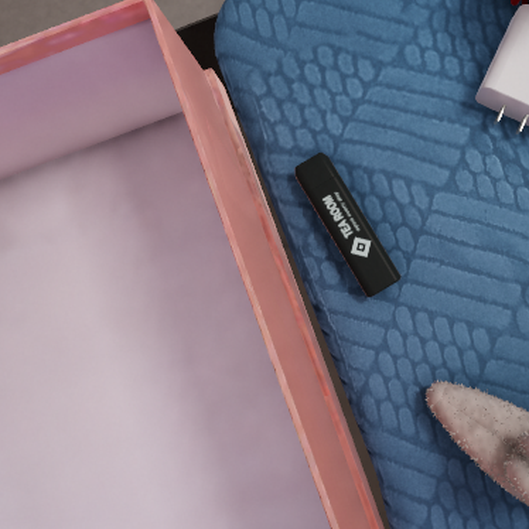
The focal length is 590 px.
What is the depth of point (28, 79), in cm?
23.6
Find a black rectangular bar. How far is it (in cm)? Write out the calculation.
Location: (375, 272)
Edges: (308, 159), (385, 288)
Size in pixels = √((385 - 308)² + (288 - 159)²) = 150 px
Physical size ≈ 7.9 cm
Distance from the camera = focal length × physical size / size in pixels = 590 × 7.9 / 150 = 31.1 cm
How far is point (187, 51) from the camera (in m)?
0.258
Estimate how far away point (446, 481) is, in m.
0.307
